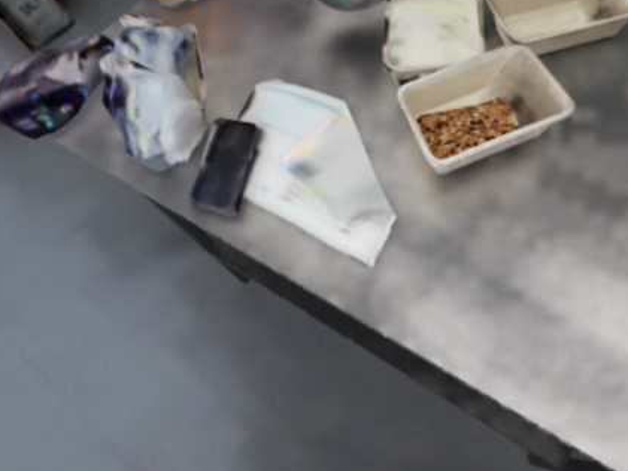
1. Work out how far the empty beige tray at (561, 26) is from the white food mixture at (454, 35).
0.187 m
2. Which of these two is further from the camera: the white paper sheets at (322, 178), pixel (346, 274)?
The white paper sheets at (322, 178)
3. Need to know the nearer one: pixel (563, 327) or the white food mixture at (454, 35).
Pixel (563, 327)
4. What's the camera's distance to the empty beige tray at (561, 26)?
0.499 m
